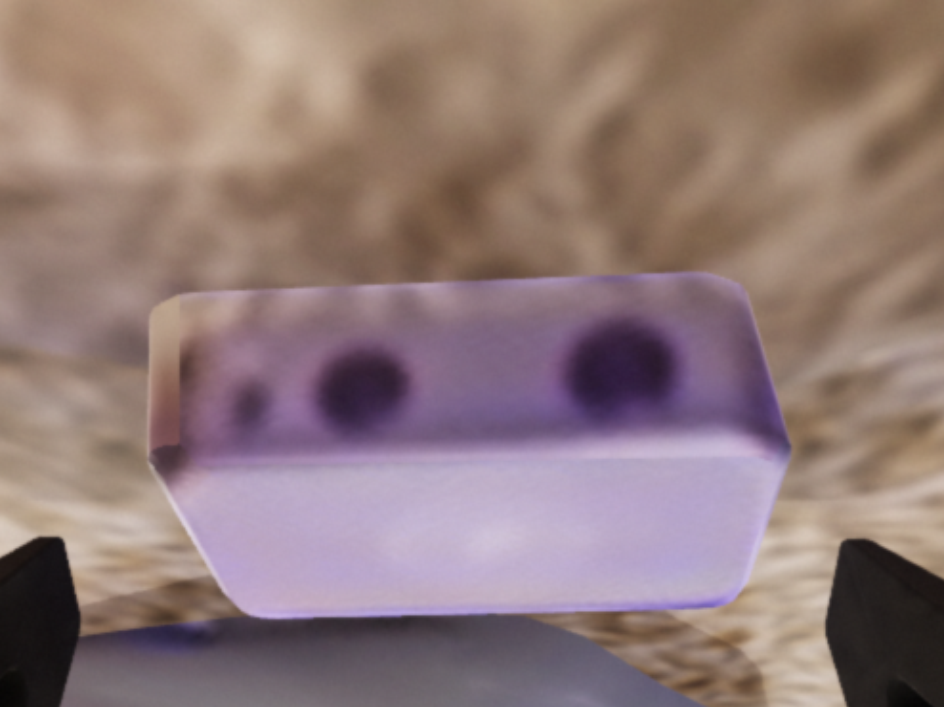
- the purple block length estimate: 3 inches
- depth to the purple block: 4 inches
